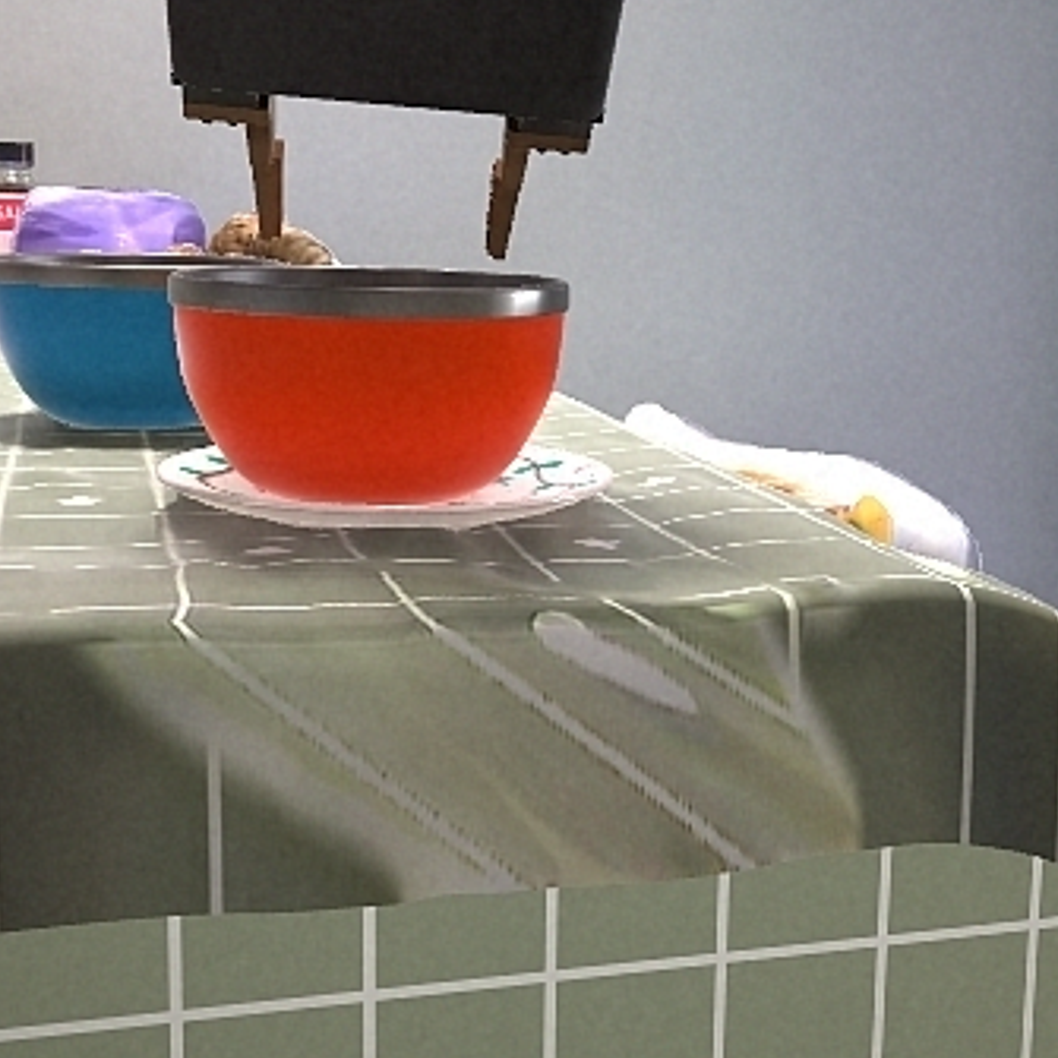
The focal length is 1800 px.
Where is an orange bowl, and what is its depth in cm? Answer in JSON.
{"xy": [273, 374], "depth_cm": 51.0}
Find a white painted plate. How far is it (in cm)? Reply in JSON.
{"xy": [210, 475], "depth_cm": 56.9}
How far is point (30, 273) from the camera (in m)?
0.70
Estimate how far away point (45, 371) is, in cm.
71.2
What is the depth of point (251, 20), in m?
0.55
